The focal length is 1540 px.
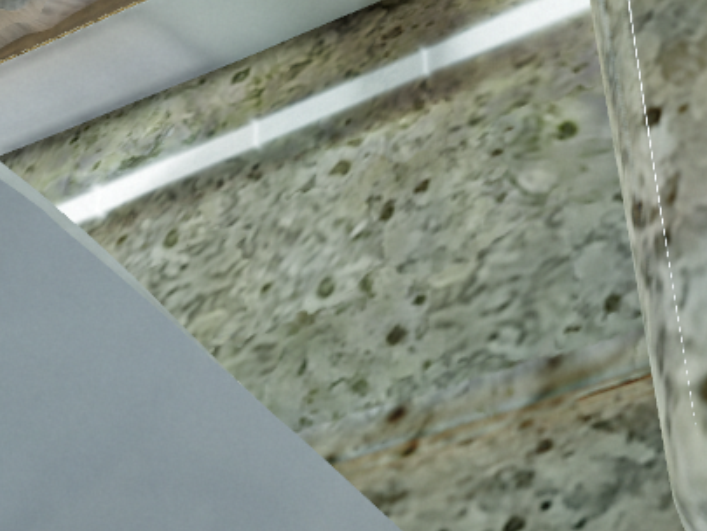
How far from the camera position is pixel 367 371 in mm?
422

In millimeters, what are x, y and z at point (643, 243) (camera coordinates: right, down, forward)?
(46, -3, 245)

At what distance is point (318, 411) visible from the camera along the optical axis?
1.388ft

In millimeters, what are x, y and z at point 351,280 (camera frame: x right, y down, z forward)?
(0, 4, 447)

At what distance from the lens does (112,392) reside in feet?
0.940

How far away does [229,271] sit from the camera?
18.84 inches

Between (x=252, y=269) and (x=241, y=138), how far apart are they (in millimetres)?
62

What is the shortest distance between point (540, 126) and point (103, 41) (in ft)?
0.555

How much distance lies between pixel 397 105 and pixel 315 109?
3.4 cm

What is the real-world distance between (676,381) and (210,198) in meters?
0.300

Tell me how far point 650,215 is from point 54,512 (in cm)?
12.5

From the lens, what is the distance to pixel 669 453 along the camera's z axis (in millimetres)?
223

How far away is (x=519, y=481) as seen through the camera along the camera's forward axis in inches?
14.71

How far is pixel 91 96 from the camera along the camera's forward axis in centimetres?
55.7

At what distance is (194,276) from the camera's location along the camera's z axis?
19.13 inches

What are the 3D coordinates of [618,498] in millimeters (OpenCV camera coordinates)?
(61, 54, 356)

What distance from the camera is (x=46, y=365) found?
0.279 m
